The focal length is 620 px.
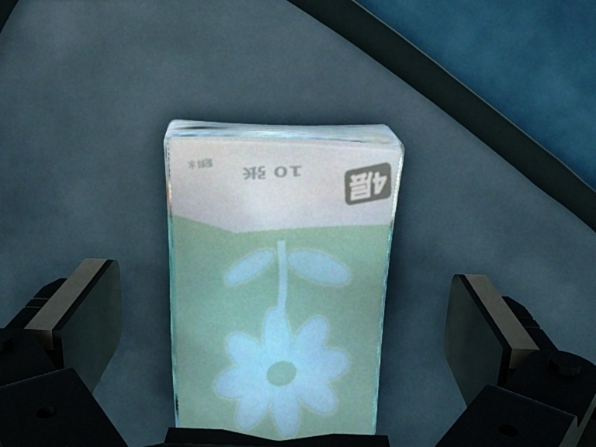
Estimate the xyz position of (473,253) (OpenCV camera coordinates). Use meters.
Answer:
(0.047, 0.008, 0.165)

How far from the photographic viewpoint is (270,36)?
14.8 centimetres

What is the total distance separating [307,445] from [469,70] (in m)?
0.107

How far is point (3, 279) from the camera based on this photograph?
16.6cm

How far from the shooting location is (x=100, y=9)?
0.145 meters

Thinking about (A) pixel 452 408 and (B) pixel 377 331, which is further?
(A) pixel 452 408

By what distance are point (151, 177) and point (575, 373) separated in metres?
0.107

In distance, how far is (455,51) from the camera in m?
0.155

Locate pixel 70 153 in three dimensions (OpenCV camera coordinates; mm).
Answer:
(-57, -18, 157)

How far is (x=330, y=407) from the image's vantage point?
0.518 ft

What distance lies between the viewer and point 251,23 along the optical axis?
147mm

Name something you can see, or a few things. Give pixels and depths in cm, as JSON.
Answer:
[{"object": "green tissue pack", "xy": [291, 322], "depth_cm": 15.0}]

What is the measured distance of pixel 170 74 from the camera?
0.493 ft

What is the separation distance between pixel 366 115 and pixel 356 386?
68mm

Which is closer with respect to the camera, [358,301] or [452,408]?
[358,301]

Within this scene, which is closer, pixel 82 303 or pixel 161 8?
pixel 82 303

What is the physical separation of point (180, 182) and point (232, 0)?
0.146 feet

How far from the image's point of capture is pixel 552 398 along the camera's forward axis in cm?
9.5
